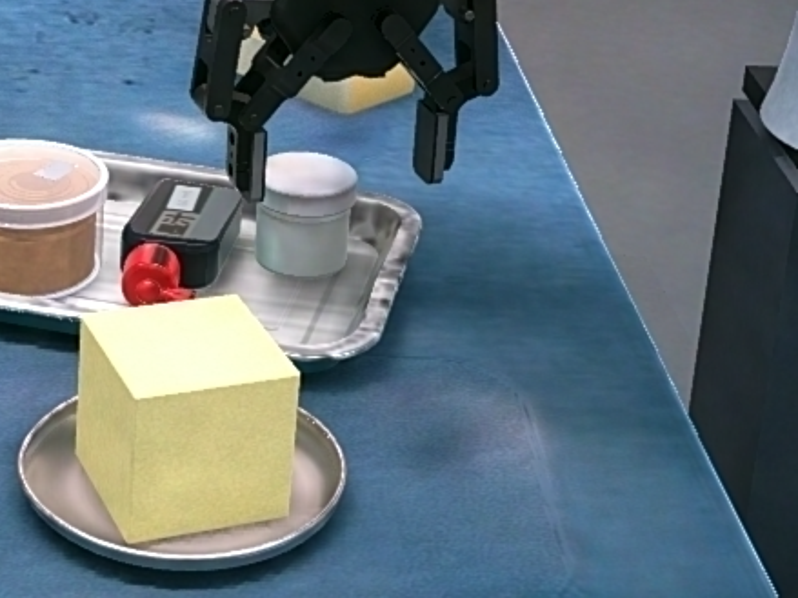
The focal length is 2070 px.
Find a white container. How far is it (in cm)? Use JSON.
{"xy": [309, 199], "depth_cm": 102.2}
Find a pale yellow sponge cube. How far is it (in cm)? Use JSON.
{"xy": [160, 408], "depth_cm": 80.5}
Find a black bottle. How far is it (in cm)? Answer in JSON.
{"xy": [159, 244], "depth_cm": 101.7}
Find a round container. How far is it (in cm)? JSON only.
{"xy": [8, 226], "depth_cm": 98.9}
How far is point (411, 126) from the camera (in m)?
1.242
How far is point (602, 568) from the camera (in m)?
0.827
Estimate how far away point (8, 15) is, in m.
1.388
